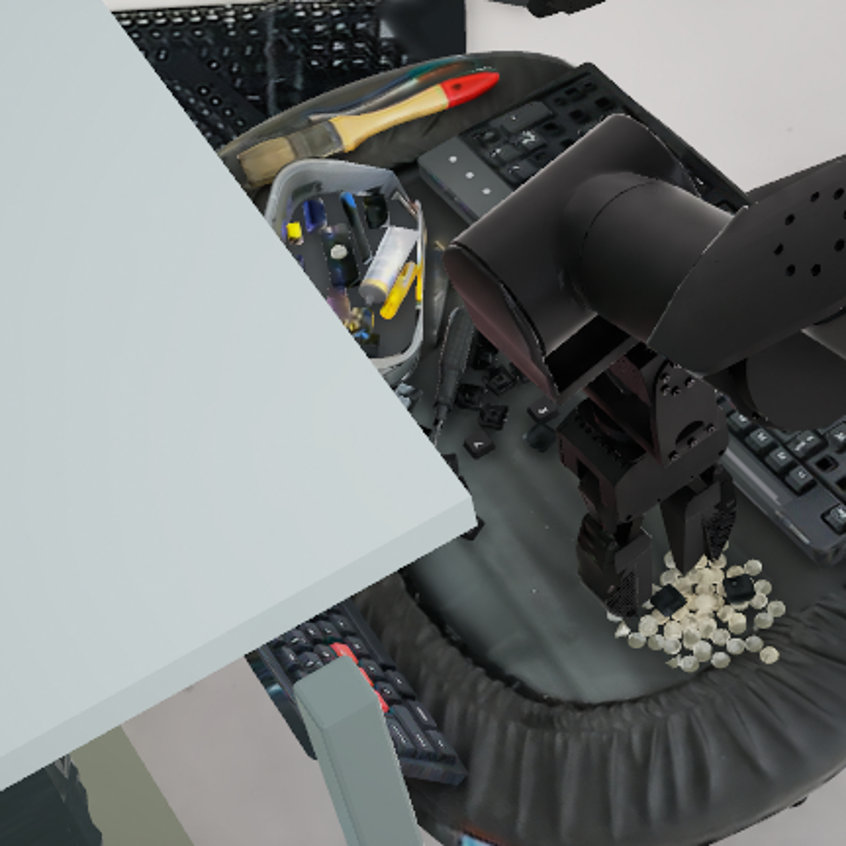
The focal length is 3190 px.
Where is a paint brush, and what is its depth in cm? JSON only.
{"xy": [316, 143], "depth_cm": 218.2}
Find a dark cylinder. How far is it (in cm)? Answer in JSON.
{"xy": [337, 235], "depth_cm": 212.7}
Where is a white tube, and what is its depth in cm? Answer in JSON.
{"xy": [388, 273], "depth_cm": 209.7}
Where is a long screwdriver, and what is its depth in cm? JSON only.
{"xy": [459, 326], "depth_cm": 205.9}
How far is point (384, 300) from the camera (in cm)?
209.9
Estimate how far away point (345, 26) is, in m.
2.83
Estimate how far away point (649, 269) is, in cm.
151.3
